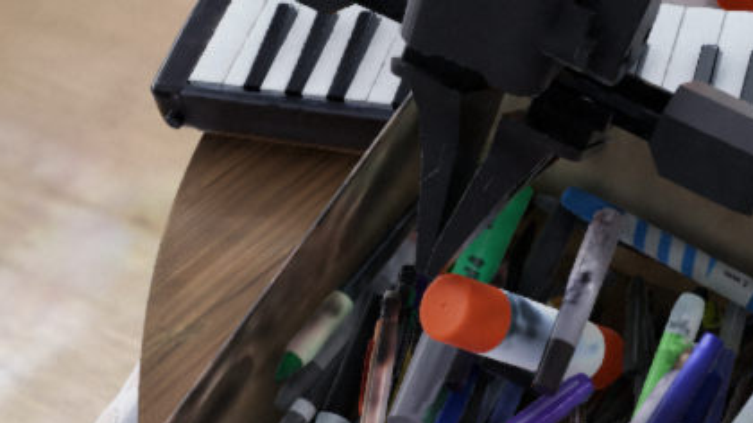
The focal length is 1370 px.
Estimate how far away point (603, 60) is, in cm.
39.1
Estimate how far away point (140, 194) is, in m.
1.98
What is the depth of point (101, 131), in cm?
206.6
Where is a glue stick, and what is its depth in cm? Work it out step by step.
Location: (470, 319)
Endpoints: (474, 352), (496, 287)
Size in pixels = sqrt((496 - 474)^2 + (352 - 287)^2) = 69 px
Actual size ≈ 2.6 cm
Depth = focal length * actual size / size in pixels = 1370 * 2.6 / 69 = 51.6 cm
